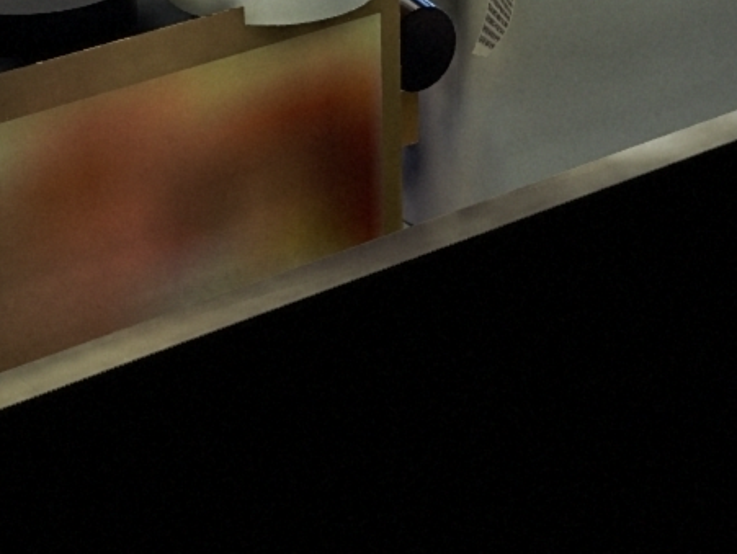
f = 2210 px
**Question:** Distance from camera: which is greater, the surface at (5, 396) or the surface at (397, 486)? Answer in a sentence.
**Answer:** That would be the surface at (397, 486).

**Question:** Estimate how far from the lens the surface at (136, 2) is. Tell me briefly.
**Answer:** Maybe 0.755 metres.

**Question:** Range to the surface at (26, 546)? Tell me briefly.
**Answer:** Roughly 0.733 metres.

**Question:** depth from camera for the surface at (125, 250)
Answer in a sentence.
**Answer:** It's roughly 0.758 metres from the lens.

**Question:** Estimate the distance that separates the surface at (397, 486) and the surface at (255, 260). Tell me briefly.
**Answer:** Approximately 0.105 metres.

